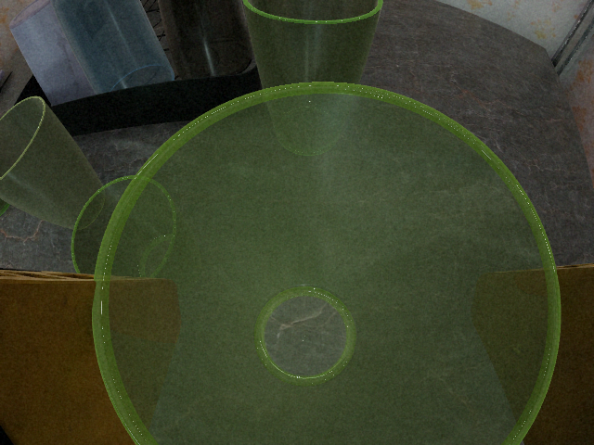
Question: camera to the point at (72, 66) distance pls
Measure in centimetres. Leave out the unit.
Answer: 21.9

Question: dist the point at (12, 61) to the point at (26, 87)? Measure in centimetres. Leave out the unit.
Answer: 40.4

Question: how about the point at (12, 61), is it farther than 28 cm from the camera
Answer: Yes

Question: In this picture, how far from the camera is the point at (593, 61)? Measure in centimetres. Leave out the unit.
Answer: 28.7

